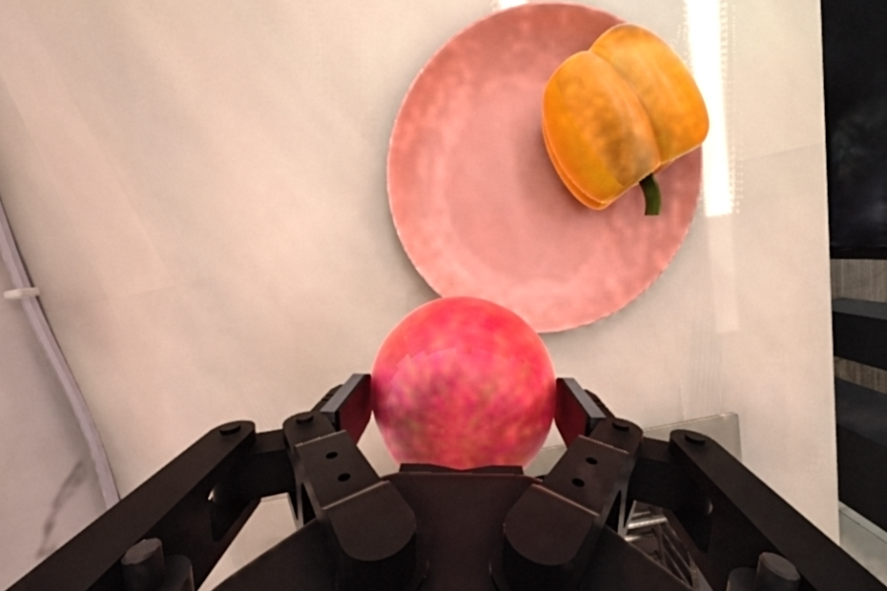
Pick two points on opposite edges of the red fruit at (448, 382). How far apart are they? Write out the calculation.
Real size ~ 7.6 cm
Edge pixels: (371, 382), (556, 382)
Size in the image = 556 - 371 = 185 px
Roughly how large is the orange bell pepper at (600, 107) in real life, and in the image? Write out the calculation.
Real size ~ 7.8 cm
Edge pixels: (551, 77), (681, 156)
Size in the image = sqrt((681 - 551)**2 + (156 - 77)**2) = 152 px
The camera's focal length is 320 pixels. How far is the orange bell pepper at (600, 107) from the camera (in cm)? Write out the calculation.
Depth = focal length * real size / size in the image = 320 * 7.8 / 152 = 16.4 cm
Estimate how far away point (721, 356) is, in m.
0.252
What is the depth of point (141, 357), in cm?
25.3
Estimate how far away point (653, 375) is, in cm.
25.5
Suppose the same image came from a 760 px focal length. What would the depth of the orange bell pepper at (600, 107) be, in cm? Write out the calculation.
Depth = focal length * real size / size in the image = 760 * 7.8 / 152 = 39.0 cm
